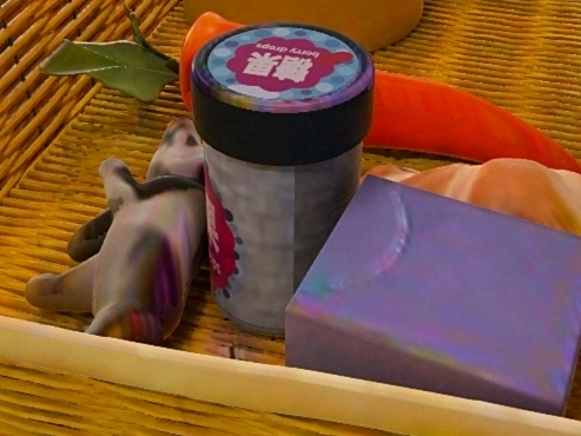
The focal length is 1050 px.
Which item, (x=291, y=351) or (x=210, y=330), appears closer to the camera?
(x=291, y=351)

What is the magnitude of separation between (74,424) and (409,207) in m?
0.10

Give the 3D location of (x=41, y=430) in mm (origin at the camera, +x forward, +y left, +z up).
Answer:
(258, 59, -51)

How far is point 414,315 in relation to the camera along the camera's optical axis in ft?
0.78

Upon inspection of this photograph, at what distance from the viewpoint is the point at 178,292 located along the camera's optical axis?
30.2cm

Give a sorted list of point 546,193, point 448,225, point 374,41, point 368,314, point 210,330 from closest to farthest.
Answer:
point 368,314
point 448,225
point 546,193
point 210,330
point 374,41

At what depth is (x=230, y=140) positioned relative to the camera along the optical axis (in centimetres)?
27.0

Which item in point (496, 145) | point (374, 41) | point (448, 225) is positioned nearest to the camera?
point (448, 225)

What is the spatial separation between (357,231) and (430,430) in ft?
0.21

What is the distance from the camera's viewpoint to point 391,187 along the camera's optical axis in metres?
0.28

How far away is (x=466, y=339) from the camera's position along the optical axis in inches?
9.05

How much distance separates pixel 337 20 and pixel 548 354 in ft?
0.79

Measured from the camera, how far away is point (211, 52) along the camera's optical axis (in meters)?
0.28

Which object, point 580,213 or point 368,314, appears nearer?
point 368,314

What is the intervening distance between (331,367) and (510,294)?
45 mm

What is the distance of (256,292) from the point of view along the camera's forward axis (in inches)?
11.84

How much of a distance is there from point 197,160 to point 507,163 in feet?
0.32

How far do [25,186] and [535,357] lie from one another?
8.37 inches

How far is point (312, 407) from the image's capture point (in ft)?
0.71

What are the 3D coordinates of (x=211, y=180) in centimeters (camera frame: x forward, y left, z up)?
(29.0, 2.2, 1.0)

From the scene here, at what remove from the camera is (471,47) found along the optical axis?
46.0 centimetres

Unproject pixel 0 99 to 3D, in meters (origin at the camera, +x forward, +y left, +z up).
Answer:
(0.381, 0.103, 0.042)
